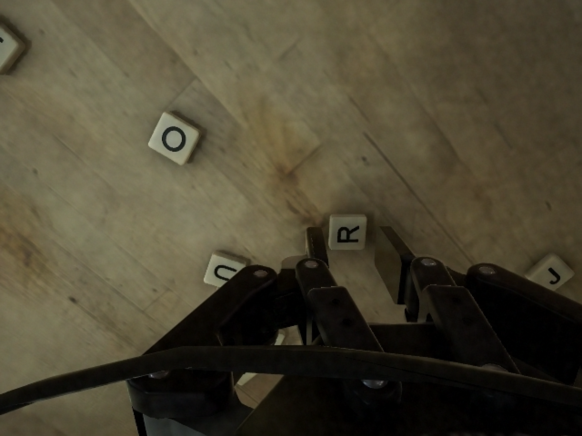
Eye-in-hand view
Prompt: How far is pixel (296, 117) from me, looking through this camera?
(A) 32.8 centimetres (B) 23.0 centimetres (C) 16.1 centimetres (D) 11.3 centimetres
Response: C

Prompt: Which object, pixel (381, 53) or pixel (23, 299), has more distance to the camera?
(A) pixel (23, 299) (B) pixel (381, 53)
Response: A

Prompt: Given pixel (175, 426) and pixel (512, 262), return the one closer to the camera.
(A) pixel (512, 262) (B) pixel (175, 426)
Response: B

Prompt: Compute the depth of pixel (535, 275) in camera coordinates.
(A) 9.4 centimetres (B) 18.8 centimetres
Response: B

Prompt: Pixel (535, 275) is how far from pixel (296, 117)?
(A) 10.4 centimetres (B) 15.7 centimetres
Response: B

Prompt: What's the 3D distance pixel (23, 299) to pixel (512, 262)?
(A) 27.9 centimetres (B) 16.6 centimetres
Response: A

